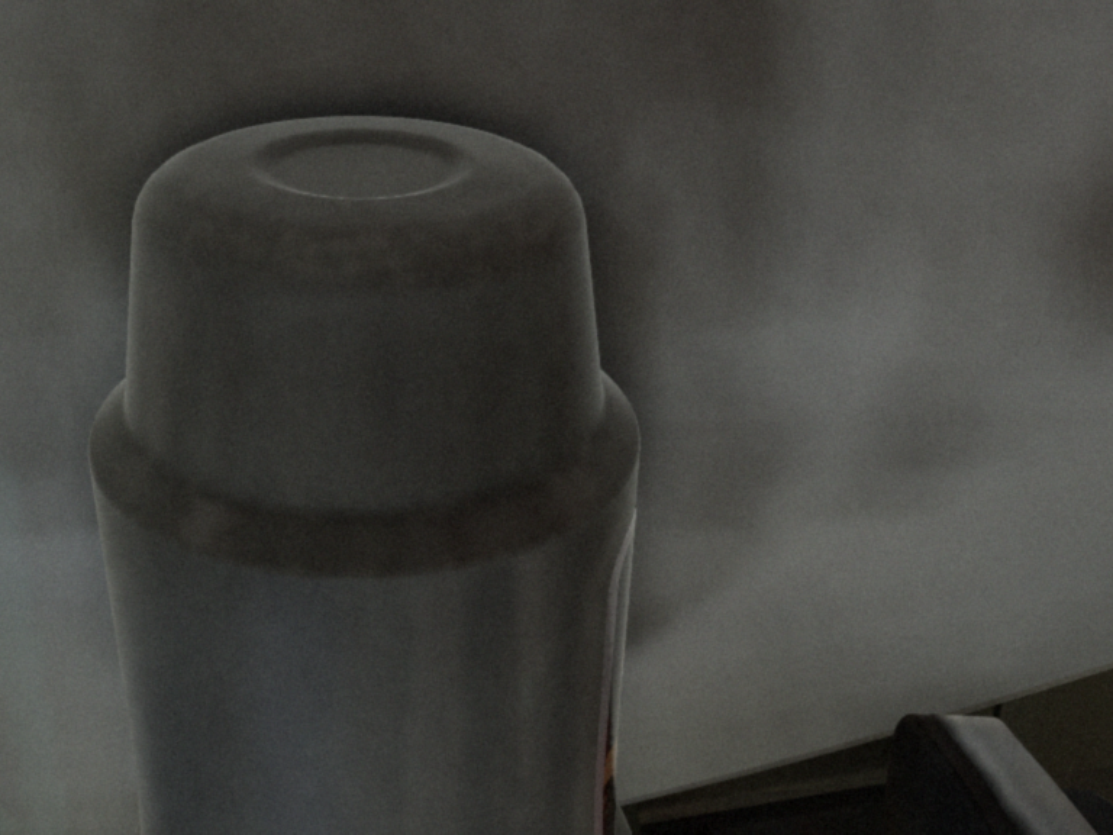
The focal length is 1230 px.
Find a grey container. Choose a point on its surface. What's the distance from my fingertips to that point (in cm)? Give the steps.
Where the fingertips would meet: at (442, 767), depth ≈ 10.2 cm
Grey container: at (332, 489), depth ≈ 7.4 cm
Forward = object depth - fingertip depth = 7.4 - 10.2 = -2.8 cm
Right of the fingertips ≈ -0.6 cm
Down from the fingertips ≈ -2.5 cm
Total distance = sqrt(forward^2 + right^2 + down^2) = sqrt((-2.8)^2 + (-0.6)^2 + (-2.5)^2) = 3.8 cm
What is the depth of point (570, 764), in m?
0.090
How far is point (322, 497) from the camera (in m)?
0.074
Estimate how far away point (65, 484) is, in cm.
11.7
